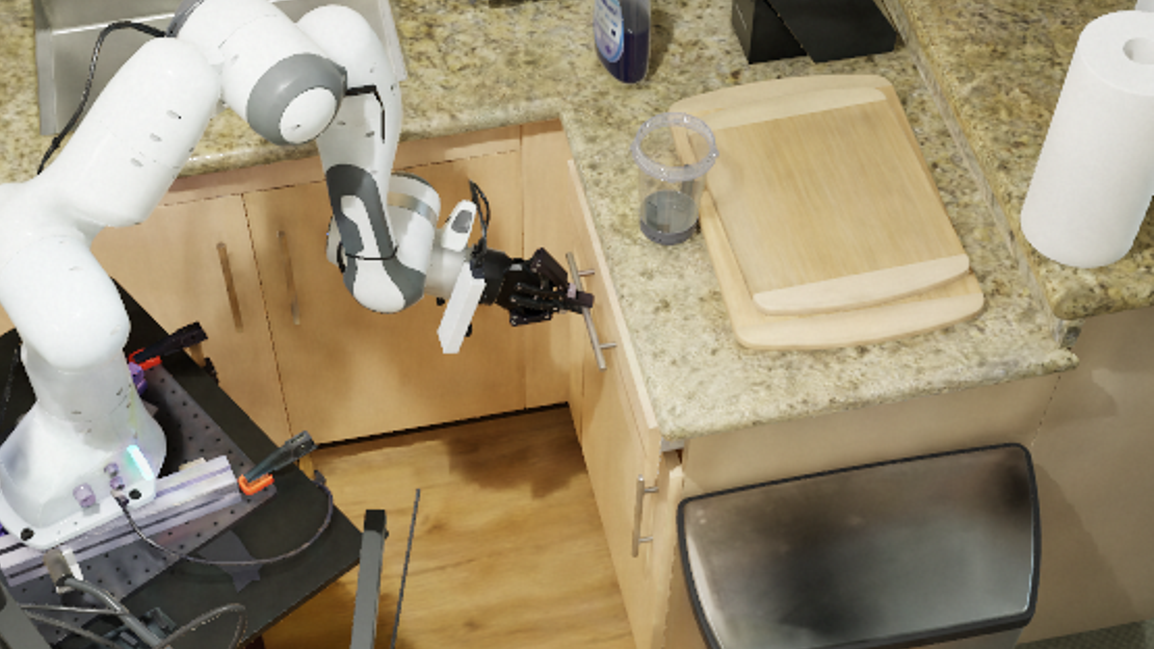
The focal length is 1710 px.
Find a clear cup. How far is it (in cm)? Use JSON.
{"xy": [660, 152], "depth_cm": 218.0}
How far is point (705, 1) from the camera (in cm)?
248.9
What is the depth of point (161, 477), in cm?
214.8
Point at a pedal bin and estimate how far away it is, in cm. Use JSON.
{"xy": [809, 643], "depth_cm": 210.3}
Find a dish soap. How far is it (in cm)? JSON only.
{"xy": [626, 48], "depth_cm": 232.8}
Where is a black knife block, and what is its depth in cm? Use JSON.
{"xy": [809, 1], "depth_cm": 230.4}
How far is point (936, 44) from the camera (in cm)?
226.0
